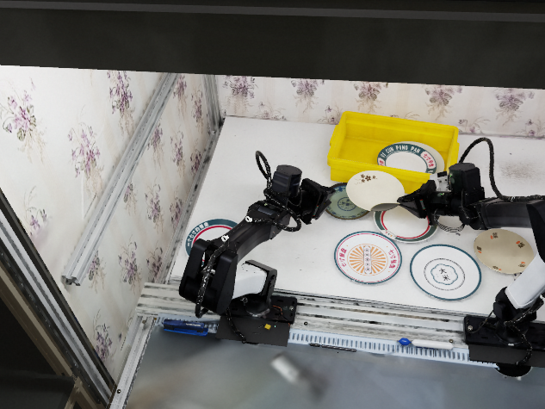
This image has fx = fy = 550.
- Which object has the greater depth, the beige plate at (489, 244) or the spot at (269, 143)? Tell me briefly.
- The spot at (269, 143) is the more distant one.
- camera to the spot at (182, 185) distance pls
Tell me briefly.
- It's roughly 1.76 m from the lens.
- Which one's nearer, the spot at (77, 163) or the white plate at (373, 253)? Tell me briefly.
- The spot at (77, 163) is closer to the camera.
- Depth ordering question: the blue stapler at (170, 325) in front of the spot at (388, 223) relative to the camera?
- Yes.
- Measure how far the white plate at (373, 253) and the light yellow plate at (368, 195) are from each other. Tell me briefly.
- I get 0.16 m.
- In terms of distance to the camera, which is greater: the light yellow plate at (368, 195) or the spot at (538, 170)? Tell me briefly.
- The spot at (538, 170) sits farther back.
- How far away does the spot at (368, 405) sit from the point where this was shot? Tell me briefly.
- It's roughly 1.23 m from the lens.
